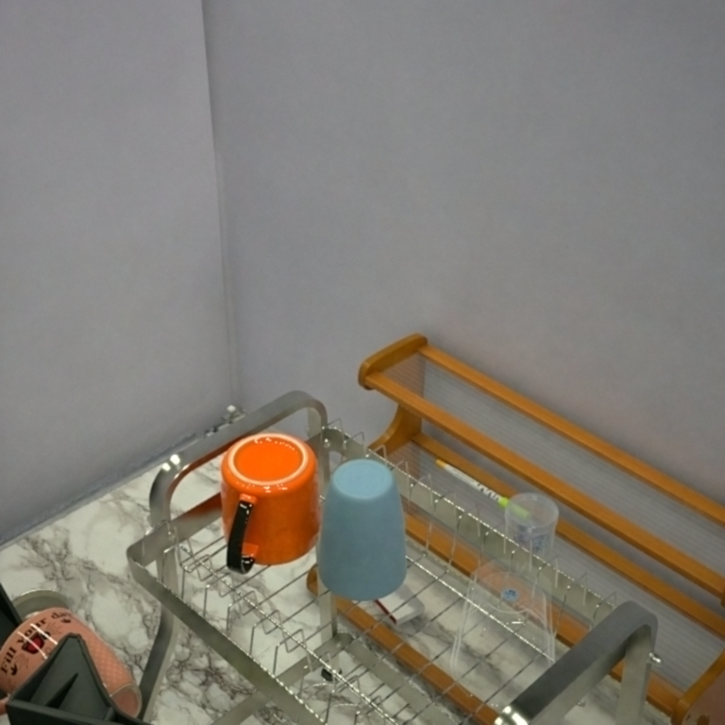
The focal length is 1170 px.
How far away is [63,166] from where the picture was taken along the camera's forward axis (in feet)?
4.698

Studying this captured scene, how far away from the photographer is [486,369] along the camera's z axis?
136.0 centimetres

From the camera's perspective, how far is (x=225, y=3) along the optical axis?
145.3cm

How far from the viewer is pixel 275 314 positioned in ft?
5.370

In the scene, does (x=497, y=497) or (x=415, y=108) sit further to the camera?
(x=497, y=497)

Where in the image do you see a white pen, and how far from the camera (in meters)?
(474, 485), 1.388 meters

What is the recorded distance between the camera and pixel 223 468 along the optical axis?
101.0 centimetres

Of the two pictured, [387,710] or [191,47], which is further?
[191,47]

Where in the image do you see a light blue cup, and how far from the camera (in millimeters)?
(375, 557), 970 millimeters

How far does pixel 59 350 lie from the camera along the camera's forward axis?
5.046ft

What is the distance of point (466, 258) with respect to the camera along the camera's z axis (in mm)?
1310

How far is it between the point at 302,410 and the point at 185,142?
411 mm

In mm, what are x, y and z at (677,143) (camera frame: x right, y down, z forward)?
(283, -197, 1049)

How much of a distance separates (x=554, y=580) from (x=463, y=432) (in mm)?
291

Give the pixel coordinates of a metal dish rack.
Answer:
(573,680)

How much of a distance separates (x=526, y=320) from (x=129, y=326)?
0.599 meters

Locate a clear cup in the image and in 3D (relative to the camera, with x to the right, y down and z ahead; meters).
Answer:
(501, 668), at (0.106, 0.233, 0.885)

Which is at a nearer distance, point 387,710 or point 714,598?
point 714,598

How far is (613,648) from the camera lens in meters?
0.861

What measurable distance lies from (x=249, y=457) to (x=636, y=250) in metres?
0.426

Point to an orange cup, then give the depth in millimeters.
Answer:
(265, 509), 993 millimeters

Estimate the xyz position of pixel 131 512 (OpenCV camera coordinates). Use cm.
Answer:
(-31.4, 20.4, 158.8)
